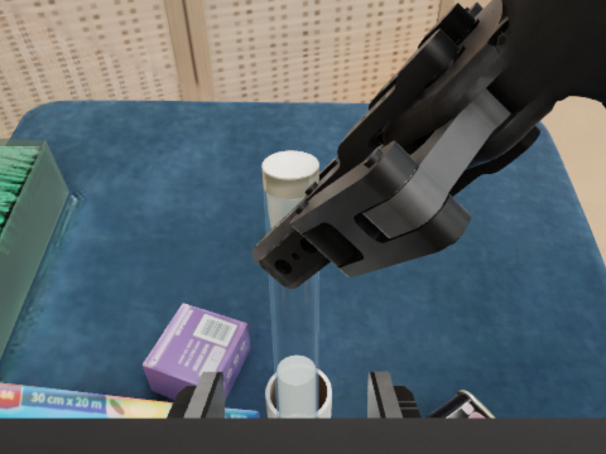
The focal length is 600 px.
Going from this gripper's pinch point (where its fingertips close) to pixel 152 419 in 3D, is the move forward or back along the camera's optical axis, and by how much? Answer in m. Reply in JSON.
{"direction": "back", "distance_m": 0.156}

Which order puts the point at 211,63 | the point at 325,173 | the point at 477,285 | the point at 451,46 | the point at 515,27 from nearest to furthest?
the point at 515,27 < the point at 451,46 < the point at 325,173 < the point at 477,285 < the point at 211,63

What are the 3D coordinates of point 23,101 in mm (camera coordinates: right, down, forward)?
(-495, -223, 1066)

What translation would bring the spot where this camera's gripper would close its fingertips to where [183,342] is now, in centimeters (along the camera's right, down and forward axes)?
(-10.0, 3.9, 30.8)

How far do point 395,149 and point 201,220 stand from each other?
0.568 meters

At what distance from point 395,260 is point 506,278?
1.670ft

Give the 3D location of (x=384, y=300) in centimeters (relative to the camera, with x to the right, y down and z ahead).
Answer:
(8.2, 7.4, 60.2)

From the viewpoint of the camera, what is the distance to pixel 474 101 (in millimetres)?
138

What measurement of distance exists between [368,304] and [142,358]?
0.733ft

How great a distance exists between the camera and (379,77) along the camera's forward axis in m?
1.259

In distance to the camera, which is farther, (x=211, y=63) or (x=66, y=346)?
(x=211, y=63)

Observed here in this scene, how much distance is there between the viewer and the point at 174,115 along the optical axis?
81.5 centimetres

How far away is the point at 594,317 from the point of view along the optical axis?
58.6cm

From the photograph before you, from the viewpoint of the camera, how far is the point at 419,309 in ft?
1.948

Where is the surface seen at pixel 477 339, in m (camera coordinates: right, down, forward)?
(0.167, 0.108, 0.569)

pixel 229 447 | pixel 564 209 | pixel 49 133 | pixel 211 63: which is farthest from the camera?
pixel 211 63

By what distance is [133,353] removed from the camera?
1.847ft

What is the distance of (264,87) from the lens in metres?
1.200

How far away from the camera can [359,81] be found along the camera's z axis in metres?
1.252

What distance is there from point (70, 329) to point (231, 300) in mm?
157

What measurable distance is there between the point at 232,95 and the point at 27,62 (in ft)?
1.218

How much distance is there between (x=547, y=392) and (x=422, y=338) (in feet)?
0.390

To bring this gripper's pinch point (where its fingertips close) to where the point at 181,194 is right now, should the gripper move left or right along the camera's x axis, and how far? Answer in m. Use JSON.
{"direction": "left", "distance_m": 0.141}

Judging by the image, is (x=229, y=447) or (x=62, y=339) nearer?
(x=229, y=447)

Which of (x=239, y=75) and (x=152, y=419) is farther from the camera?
(x=239, y=75)

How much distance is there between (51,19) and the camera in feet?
3.232

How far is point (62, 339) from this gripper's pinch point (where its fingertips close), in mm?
432
